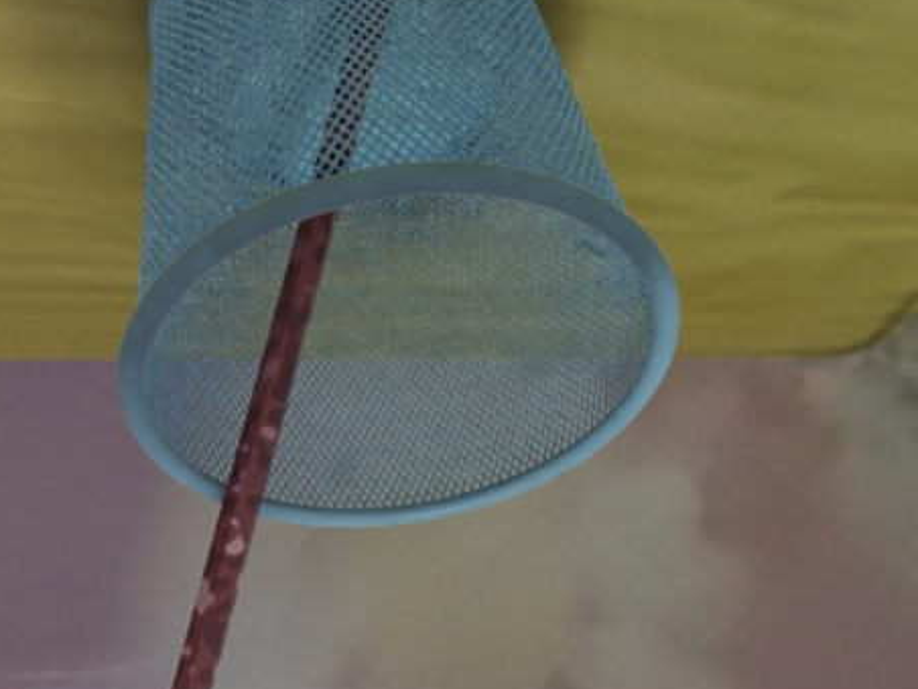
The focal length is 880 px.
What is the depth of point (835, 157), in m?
0.251
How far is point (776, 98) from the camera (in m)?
0.231
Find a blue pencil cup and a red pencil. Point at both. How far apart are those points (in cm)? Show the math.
Blue pencil cup: at (277, 59), depth ≈ 12.8 cm
Red pencil: at (230, 527), depth ≈ 15.6 cm
Offset in the image plane ≈ 7.2 cm
Depth offset = 15.6 - 12.8 = 2.8 cm
Total distance = √(offset in the image plane² + depth offset²) = √(7.2² + 2.8²) = 7.7 cm
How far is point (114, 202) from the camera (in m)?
0.229
